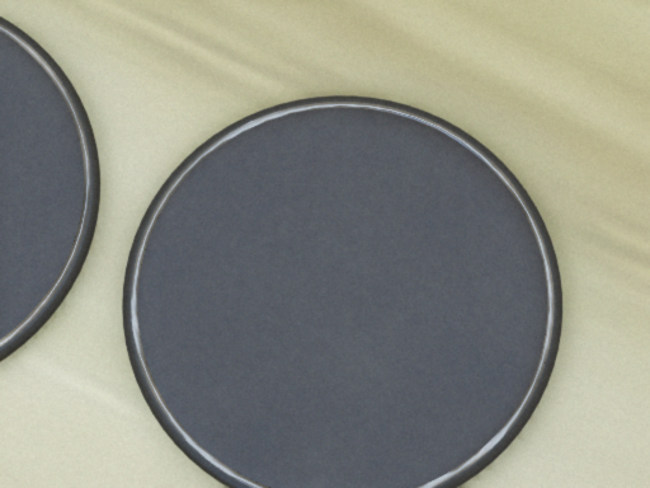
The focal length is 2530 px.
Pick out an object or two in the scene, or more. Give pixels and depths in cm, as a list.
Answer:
- black coaster (429, 348): 63.3 cm

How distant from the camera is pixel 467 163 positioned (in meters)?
0.65

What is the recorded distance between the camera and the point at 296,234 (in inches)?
25.29

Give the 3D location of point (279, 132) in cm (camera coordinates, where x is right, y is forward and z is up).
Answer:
(-1.2, 65.1, 2.9)

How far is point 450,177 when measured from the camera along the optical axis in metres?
0.65

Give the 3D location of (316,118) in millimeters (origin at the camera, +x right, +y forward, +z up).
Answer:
(-2, 652, 32)

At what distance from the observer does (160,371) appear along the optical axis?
2.071 feet

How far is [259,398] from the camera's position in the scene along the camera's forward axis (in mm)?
629

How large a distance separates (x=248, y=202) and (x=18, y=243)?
0.06 meters

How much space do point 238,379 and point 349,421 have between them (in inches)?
1.17

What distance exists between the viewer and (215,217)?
64.4 cm

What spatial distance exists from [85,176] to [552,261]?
0.398 feet

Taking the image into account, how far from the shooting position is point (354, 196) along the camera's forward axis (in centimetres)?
64.6

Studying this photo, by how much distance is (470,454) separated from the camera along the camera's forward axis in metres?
0.62

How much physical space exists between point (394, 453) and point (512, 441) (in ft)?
0.10
